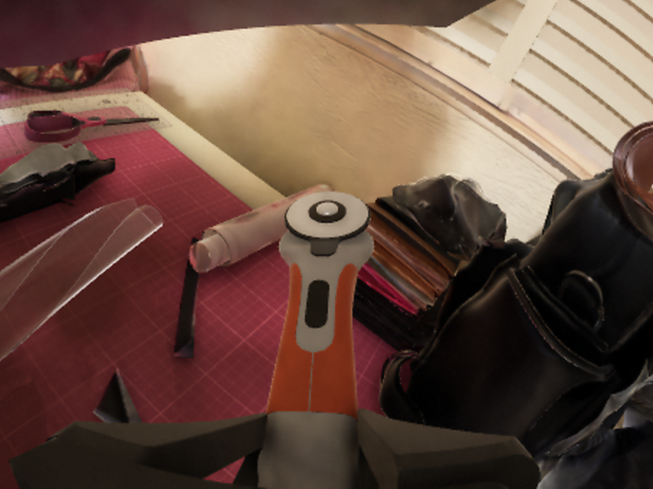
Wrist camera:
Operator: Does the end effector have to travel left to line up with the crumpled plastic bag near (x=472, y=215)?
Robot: no
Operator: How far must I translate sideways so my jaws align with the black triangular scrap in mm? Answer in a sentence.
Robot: The side-to-side move that centers the gripper on the black triangular scrap is 144 mm left.
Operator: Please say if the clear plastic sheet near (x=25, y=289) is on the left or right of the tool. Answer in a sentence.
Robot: To grasp the clear plastic sheet near (x=25, y=289), the jaws have to slide left.
